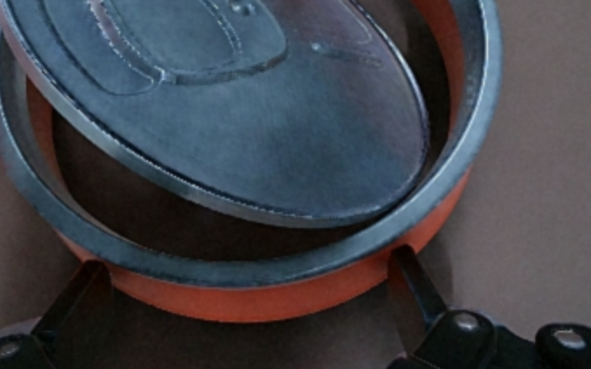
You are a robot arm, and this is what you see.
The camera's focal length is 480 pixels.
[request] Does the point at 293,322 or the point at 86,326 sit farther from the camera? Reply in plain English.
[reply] From the camera's viewpoint, the farther of the point at 293,322 and the point at 86,326 is the point at 293,322.
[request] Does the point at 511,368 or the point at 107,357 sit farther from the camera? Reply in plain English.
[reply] From the camera's viewpoint, the farther of the point at 511,368 and the point at 107,357 is the point at 107,357.
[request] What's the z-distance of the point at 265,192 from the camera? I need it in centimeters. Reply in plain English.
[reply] The point at 265,192 sits 11.4 cm from the camera.
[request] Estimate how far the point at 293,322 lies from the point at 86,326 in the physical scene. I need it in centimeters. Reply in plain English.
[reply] The point at 86,326 and the point at 293,322 are 7.0 cm apart.
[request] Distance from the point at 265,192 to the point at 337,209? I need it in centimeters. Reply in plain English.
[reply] The estimated distance from the point at 265,192 to the point at 337,209 is 2.0 cm.
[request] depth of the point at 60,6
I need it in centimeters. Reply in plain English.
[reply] By my estimate, the point at 60,6 is 11.2 cm from the camera.
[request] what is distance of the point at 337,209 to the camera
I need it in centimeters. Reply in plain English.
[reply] The depth of the point at 337,209 is 12.4 cm.
